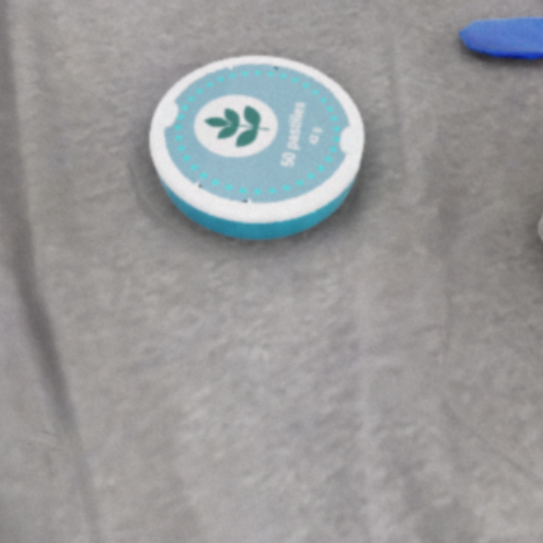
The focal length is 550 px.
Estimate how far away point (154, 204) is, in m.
0.206
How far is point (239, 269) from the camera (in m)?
0.194
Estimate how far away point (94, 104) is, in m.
0.229
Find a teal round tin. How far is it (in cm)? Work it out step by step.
Position in the image: (246, 162)
Endpoints: (150, 147), (363, 147)
Size in pixels = 363 - 150 = 213 px
Actual size: about 7.5 cm
Distance from the camera = focal length * actual size / size in pixels = 550 * 7.5 / 213 = 19.4 cm
